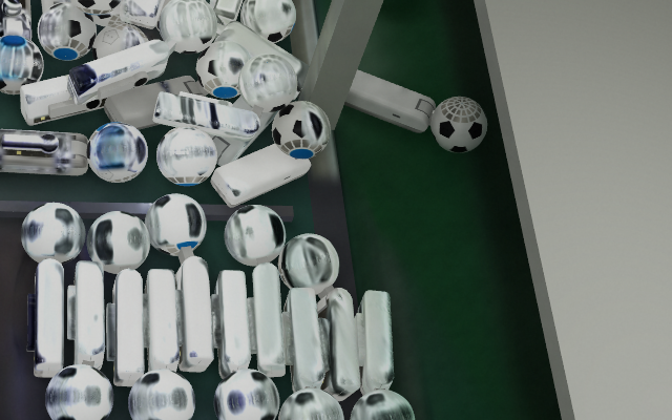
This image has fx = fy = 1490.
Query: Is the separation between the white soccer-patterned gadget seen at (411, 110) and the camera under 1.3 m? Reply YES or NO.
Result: NO.
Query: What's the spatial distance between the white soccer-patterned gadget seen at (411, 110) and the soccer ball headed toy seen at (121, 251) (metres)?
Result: 0.39
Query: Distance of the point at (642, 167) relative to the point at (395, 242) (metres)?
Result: 0.57
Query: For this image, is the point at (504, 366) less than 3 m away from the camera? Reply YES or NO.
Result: YES.
